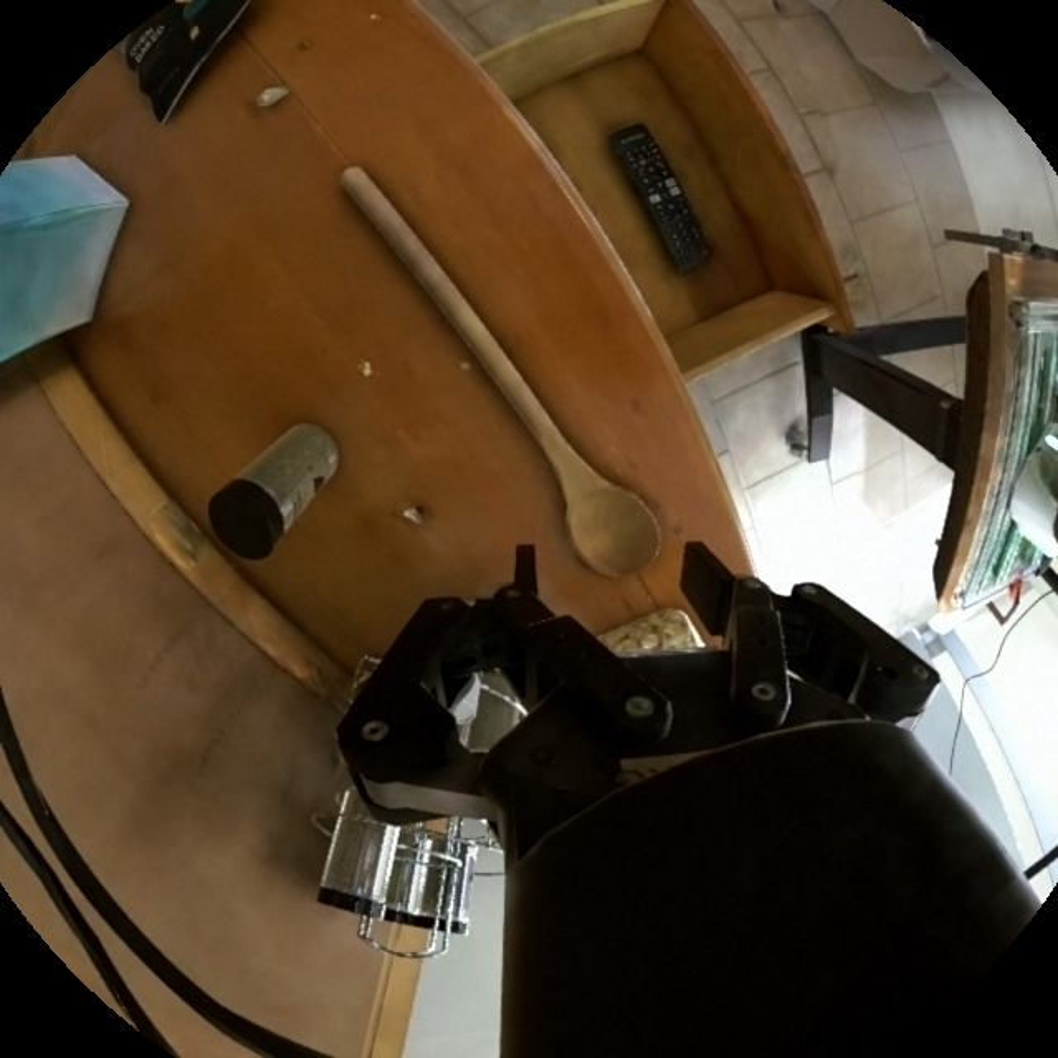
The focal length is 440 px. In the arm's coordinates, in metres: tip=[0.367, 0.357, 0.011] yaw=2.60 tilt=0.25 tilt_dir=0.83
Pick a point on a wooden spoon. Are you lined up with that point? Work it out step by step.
Wooden spoon: pixel (615, 534)
Spot straight below the gripper: (590, 448)
Offset right in the picture ≈ 0.020 m
Offset up in the picture ≈ -0.058 m
Picture right, in the arm's axes = (cos(yaw), sin(yaw)) = (cos(2.60), sin(2.60)) = (-0.857, 0.516)
Picture up, in the arm's axes = (-sin(yaw), cos(yaw)) = (-0.516, -0.857)
Move = offset right × picture right + offset up × picture up = 0.020 × (-0.857, 0.516) + (-0.058) × (-0.516, -0.857) = (0.013, 0.060) m
Goal = tip + move = (0.367, 0.357) + (0.013, 0.060) = (0.380, 0.417) m
Distance to move = √(0.013² + 0.060²) = 0.061 m
Lined up (within 0.02 m)? 0.061 ≥ 0.02, so no
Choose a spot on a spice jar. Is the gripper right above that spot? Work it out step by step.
Spice jar: pixel (283, 471)
Spot straight below the gripper: (590, 448)
Offset right in the picture ≈ -0.170 m
Offset up in the picture ≈ 0.015 m, after correcting for the viewing angle (in raw pixels, the point is below the landing spot)
Picture right, in the arm's axes = (cos(yaw), sin(yaw)) = (cos(2.60), sin(2.60)) = (-0.857, 0.516)
Picture up, in the arm's axes = (-sin(yaw), cos(yaw)) = (-0.516, -0.857)
Move = offset right × picture right + offset up × picture up = -0.170 × (-0.857, 0.516) + 0.015 × (-0.516, -0.857) = (0.138, -0.101) m
Goal = tip + move = (0.367, 0.357) + (0.138, -0.101) = (0.505, 0.256) m
Distance to move = √(0.138² + (-0.101)²) = 0.171 m
Lined up (within 0.02 m)? 0.171 ≥ 0.02, so no
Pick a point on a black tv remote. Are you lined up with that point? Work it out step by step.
Black tv remote: pixel (627, 144)
Spot straight below the gripper: (590, 448)
Offset right in the picture ≈ 0.052 m
Offset up in the picture ≈ 0.246 m
Picture right, in the arm's axes = (cos(yaw), sin(yaw)) = (cos(2.60), sin(2.60)) = (-0.857, 0.516)
Picture up, in the arm's axes = (-sin(yaw), cos(yaw)) = (-0.516, -0.857)
Move = offset right × picture right + offset up × picture up = 0.052 × (-0.857, 0.516) + 0.246 × (-0.516, -0.857) = (-0.171, -0.184) m
Goal = tip + move = (0.367, 0.357) + (-0.171, -0.184) = (0.196, 0.173) m
Distance to move = √((-0.171)² + (-0.184)²) = 0.251 m
Lined up (within 0.02 m)? 0.251 ≥ 0.02, so no
